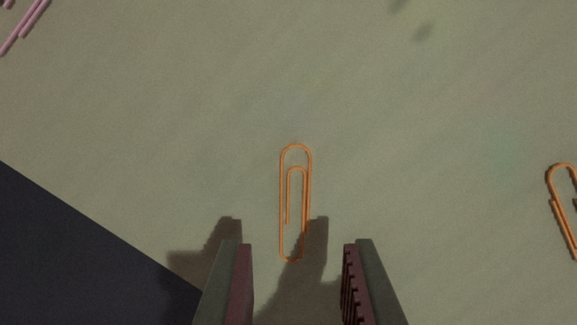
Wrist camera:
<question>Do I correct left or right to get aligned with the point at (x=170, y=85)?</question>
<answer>It's left for the point at (x=170, y=85).</answer>
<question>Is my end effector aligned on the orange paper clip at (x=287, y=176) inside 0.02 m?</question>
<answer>Yes.</answer>
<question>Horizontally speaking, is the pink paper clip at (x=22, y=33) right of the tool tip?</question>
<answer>No.</answer>
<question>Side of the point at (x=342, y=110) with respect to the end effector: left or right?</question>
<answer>Right, no doubt.</answer>
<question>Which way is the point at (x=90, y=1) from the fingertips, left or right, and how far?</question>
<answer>5.7 cm left, more or less.</answer>
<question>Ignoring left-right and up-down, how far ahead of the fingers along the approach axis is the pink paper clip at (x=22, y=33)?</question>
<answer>3.9 cm in the pointing direction.</answer>
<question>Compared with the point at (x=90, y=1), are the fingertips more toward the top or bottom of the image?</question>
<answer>The fingertips are closer to the bottom edge than the point at (x=90, y=1).</answer>
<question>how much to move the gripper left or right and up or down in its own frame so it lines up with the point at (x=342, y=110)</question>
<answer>Go 1.4 cm right and 3.0 cm up.</answer>
